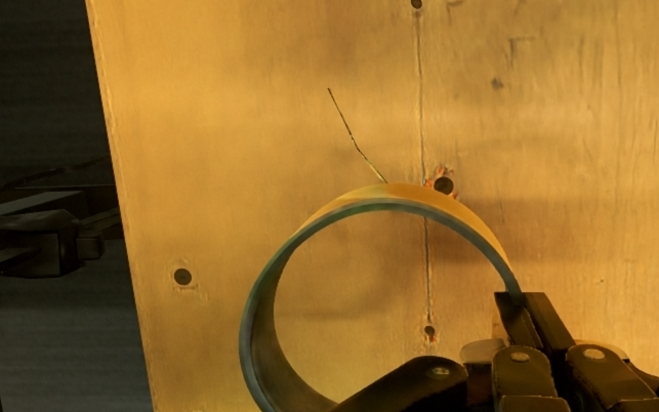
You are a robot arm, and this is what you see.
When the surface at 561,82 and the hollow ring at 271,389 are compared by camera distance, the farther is the surface at 561,82.
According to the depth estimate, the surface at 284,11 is 9.6 in from the camera.
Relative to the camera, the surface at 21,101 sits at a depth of 48.5 in.
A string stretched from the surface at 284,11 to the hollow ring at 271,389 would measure 6.2 in.
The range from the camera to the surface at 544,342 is 5.1 in.
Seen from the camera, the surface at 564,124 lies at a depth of 9.1 in.
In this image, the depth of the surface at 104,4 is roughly 10.2 in.
